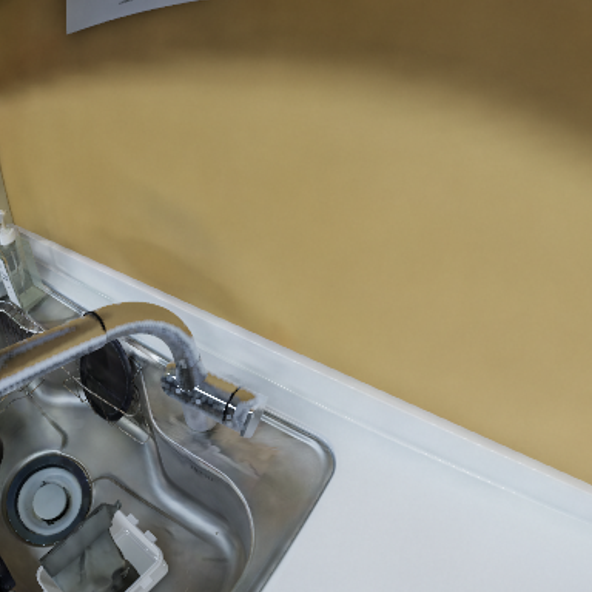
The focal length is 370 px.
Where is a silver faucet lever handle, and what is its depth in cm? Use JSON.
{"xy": [244, 404], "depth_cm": 38.3}
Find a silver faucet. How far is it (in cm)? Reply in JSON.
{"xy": [201, 407], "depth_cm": 40.9}
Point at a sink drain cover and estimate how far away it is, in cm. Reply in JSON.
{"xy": [51, 501], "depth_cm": 55.0}
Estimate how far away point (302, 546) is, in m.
0.355
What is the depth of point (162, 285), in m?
0.564
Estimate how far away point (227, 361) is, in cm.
55.3
